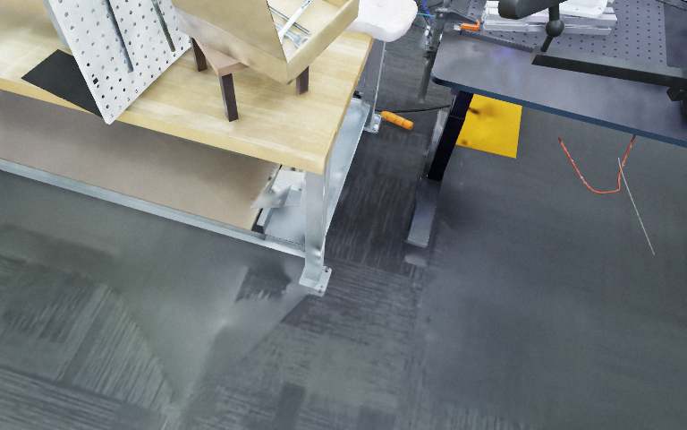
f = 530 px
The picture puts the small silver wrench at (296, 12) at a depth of 98.4 cm.
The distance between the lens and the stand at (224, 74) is 93.7 cm.
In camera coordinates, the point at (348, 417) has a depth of 146.8 cm.
